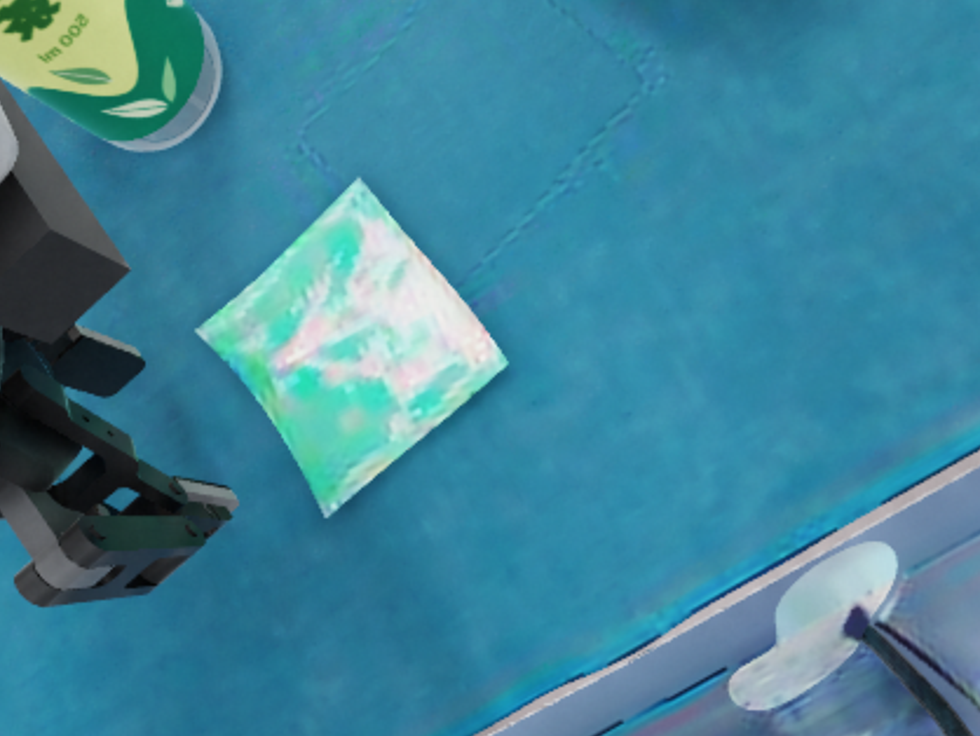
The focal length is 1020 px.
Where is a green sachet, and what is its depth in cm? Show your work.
Position in the image: (371, 350)
Edges: (265, 412), (436, 269)
Size in the image = sqrt((436 - 265)^2 + (412 - 269)^2) = 223 px
Real size ≈ 8.8 cm
Depth = focal length * real size / size in the image = 1020 * 8.8 / 223 = 40.3 cm
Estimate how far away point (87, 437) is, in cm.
29.6
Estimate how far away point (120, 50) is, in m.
0.37
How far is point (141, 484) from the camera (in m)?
0.31
